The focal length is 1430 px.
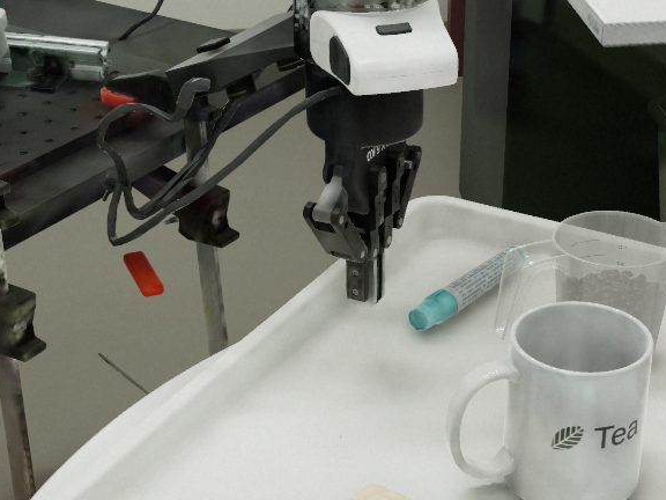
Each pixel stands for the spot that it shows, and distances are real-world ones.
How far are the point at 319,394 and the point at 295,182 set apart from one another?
80.02 inches

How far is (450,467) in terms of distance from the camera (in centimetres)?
87.2

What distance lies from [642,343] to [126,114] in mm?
432

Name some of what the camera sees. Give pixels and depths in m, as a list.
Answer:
- white mug (571, 416): 0.797 m

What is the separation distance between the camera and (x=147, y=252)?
2.692m

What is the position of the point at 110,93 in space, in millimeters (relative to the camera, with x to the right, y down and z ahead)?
(-166, -117, 1070)

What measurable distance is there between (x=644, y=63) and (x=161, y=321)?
927 millimetres

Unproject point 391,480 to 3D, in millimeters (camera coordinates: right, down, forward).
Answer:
(35, 139, 860)

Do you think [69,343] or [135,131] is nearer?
[135,131]

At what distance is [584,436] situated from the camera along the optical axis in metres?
0.803

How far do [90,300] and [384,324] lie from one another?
62.36 inches

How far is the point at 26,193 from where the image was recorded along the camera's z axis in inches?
37.90

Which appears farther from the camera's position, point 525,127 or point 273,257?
point 273,257

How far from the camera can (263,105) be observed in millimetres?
1138

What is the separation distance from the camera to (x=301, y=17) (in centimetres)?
86.8

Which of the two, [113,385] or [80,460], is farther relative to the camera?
[113,385]

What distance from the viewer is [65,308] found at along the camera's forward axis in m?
2.511

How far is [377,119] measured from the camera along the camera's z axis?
0.882 metres
